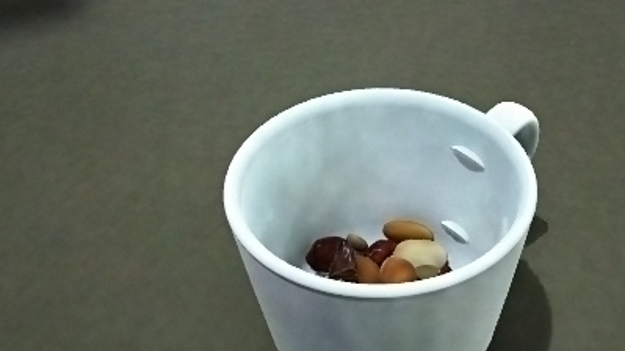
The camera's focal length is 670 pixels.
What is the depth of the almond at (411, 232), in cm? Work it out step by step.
Physical size ≈ 2.0 cm
Edge pixels: (382, 232), (432, 232)
Size in pixels = 432 − 382 = 50 px
Depth = focal length × physical size ÷ size in pixels = 670 × 2.0 ÷ 50 = 26.8 cm
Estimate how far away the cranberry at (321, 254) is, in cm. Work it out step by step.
Physical size ≈ 1.4 cm
Edge pixels: (314, 270), (331, 236)
Size in pixels = √((331 − 314)² + (270 − 236)²) = 38 px
Depth = focal length × physical size ÷ size in pixels = 670 × 1.4 ÷ 38 = 24.7 cm
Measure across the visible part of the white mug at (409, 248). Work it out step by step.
Physical size ≈ 7.5 cm
Edge pixels: (238, 244), (521, 252)
Size in pixels = √((521 − 238)² + (252 − 244)²) = 283 px
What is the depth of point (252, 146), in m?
0.207
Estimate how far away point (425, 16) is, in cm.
41.9
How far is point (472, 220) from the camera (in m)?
0.240
